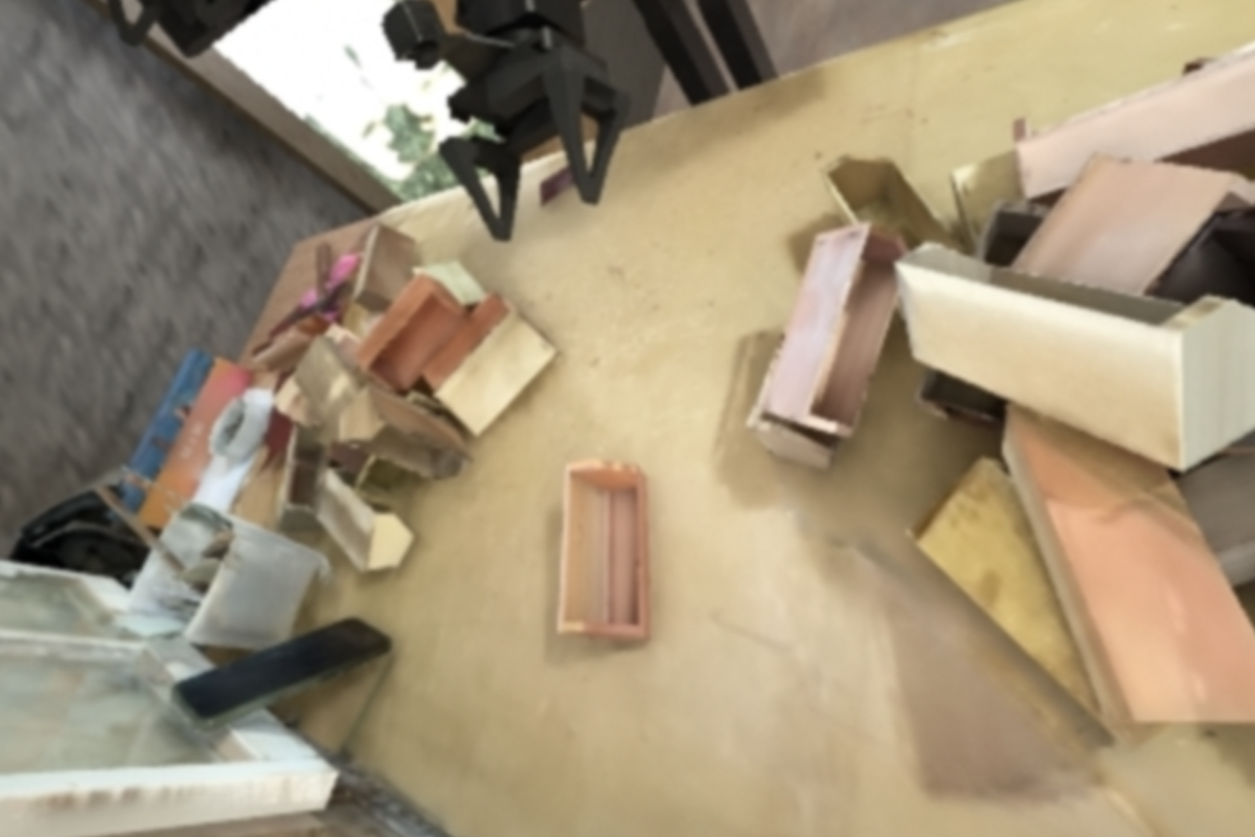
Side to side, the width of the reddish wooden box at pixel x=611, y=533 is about 6.5 centimetres.
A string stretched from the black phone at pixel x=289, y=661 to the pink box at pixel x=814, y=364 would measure 51.1 centimetres.
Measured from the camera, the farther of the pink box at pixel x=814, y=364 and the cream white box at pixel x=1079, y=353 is the pink box.
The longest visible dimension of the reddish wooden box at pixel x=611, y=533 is 12.7 centimetres.
